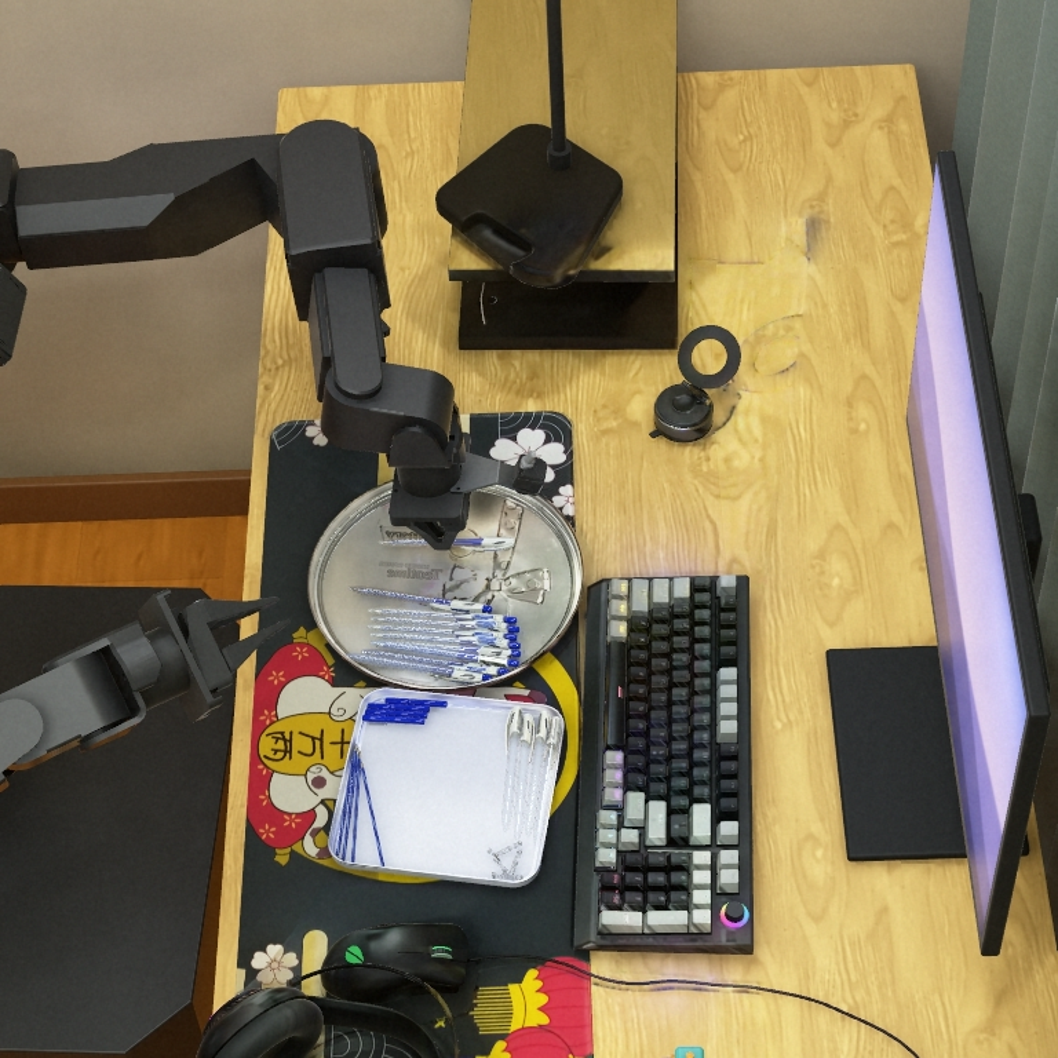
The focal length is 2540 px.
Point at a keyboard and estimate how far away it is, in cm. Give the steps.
Pixel: (659, 865)
Edges: (581, 764), (751, 764)
Size in the image = 751 - 581 = 170 px
Real size: about 14.9 cm
Depth = focal length * real size / size in the image = 2540 * 14.9 / 170 = 222.6 cm
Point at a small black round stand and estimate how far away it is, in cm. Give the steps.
Pixel: (677, 407)
Edges: (671, 440), (722, 328)
Size in the image = sqrt((722 - 671)^2 + (440 - 328)^2) = 123 px
Real size: about 12.0 cm
Depth = focal length * real size / size in the image = 2540 * 12.0 / 123 = 247.8 cm
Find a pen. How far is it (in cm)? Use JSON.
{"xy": [474, 677], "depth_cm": 227.9}
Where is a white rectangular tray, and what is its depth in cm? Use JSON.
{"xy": [458, 790], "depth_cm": 221.5}
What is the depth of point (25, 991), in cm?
267.1
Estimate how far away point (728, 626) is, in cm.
227.5
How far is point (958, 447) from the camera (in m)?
1.975
